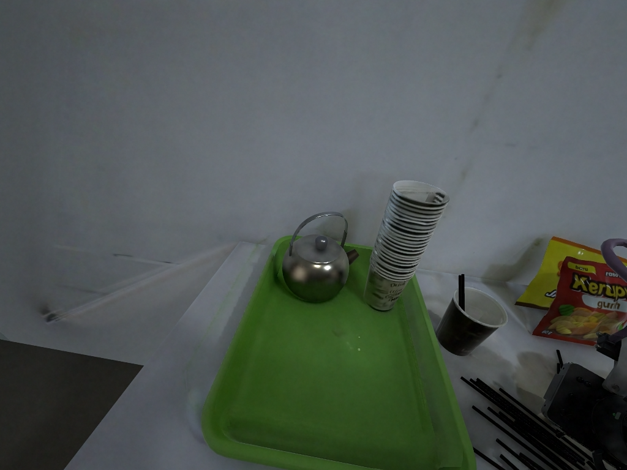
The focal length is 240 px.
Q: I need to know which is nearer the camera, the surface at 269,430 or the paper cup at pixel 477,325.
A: the surface at 269,430
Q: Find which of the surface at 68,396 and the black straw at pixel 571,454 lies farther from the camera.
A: the surface at 68,396
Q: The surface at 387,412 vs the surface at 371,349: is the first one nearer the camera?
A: yes
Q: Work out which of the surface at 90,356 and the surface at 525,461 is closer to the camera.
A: the surface at 525,461
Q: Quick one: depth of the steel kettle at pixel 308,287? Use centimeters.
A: 38.3 cm
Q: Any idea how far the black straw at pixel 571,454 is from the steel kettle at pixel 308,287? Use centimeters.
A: 36.8 cm
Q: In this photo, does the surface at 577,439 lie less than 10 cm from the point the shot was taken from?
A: no
